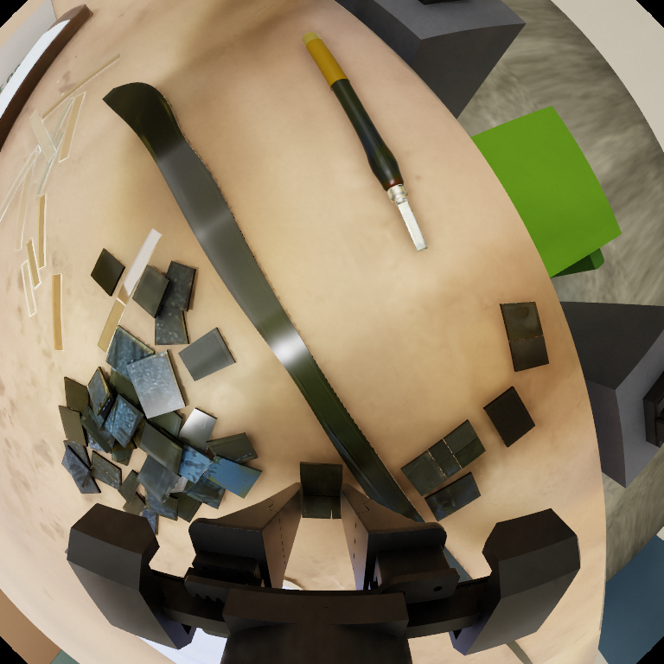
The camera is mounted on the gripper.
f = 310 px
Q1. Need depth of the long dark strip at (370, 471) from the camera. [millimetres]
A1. about 180 mm

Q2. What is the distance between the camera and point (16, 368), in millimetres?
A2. about 177 mm

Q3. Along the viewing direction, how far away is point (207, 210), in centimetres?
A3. about 16.4 cm

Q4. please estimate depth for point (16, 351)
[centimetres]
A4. about 17.6 cm

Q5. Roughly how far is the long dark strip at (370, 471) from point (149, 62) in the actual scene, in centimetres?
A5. about 35.2 cm

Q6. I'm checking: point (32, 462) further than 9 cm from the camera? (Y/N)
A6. Y

